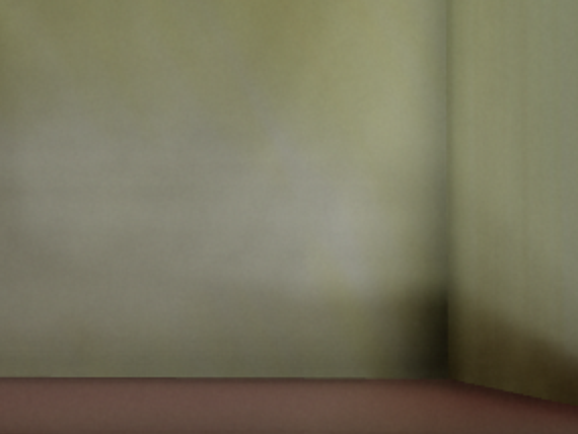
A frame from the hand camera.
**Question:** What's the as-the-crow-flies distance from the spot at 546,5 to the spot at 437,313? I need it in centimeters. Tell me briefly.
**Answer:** Close to 5.4 cm.

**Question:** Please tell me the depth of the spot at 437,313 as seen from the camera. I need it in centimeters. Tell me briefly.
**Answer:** Looks like 18.8 cm.

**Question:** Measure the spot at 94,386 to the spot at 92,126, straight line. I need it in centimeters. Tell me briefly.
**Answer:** Roughly 4.0 cm.

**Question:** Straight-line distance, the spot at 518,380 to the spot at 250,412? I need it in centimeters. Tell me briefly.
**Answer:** Approximately 4.4 cm.

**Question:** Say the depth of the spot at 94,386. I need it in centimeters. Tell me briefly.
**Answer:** Approximately 16.0 cm.

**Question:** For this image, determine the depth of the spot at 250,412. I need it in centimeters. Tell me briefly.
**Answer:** Maybe 12.3 cm.

